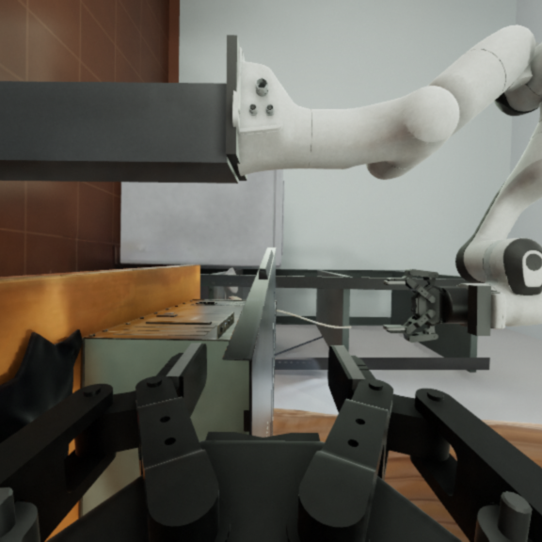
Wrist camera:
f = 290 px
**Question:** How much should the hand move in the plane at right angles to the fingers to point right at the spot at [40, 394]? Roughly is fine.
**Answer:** Jog 17 centimetres to the left and 6 centimetres down.

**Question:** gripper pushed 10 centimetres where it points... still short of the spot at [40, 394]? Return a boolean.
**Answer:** false

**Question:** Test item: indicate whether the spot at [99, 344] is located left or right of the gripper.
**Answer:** That's left.

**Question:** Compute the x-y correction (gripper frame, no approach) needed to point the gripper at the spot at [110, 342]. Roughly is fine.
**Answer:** Aligning the claw with the spot at [110, 342] in the gripper's own frame takes 16 centimetres to the left and 4 centimetres down.

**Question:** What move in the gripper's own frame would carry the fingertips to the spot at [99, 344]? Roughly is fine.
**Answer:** Using the gripper's own axes, the move from the fingertips to the spot at [99, 344] is 17 centimetres to the left, 4 centimetres down and 14 centimetres forward.

